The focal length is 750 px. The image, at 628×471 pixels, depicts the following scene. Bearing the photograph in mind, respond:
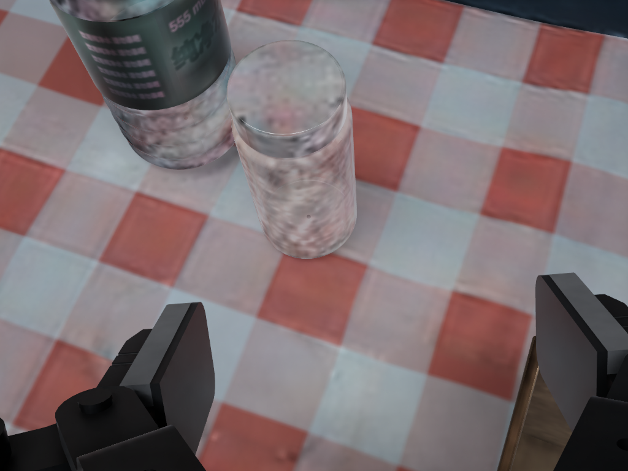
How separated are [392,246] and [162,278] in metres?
0.11

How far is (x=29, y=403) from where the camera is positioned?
33.0cm

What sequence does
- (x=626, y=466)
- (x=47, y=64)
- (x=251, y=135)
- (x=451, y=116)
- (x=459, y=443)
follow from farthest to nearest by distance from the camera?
(x=47, y=64)
(x=451, y=116)
(x=459, y=443)
(x=251, y=135)
(x=626, y=466)

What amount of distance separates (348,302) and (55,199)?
15.7 cm

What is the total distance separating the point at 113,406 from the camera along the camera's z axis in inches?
4.40

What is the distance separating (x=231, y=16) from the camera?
419 millimetres

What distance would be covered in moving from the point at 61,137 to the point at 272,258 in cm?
13.4

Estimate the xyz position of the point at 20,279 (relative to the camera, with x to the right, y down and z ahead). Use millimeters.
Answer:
(-140, 21, 357)

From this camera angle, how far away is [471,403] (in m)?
0.32

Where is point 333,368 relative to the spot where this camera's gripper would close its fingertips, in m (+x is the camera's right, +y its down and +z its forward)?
(-0.003, 0.038, 0.171)

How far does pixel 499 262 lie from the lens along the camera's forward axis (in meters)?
0.34

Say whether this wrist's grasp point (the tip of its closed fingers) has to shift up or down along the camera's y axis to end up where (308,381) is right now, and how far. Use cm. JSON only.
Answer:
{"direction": "down", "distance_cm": 4.3}

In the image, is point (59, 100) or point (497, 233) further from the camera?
point (59, 100)

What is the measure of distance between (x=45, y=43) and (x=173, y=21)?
17.0cm

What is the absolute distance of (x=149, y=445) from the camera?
0.299ft

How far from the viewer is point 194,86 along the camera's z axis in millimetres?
319

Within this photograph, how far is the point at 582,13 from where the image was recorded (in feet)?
1.32

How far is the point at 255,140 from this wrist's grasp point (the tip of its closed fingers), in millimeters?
126

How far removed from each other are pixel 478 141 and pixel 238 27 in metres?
0.15

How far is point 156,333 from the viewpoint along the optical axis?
138 millimetres

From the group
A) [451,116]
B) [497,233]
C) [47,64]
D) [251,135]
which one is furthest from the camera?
[47,64]

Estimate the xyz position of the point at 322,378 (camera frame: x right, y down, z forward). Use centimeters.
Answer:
(0.4, 6.2, 32.5)

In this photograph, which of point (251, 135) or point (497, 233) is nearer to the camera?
point (251, 135)

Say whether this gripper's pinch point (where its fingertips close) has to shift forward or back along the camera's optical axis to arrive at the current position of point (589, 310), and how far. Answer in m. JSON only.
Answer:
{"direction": "back", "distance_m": 0.026}

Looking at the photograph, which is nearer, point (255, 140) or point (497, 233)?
point (255, 140)

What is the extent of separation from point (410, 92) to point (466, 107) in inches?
1.16

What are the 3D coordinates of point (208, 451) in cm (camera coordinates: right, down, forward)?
(-4.4, 9.1, 31.6)
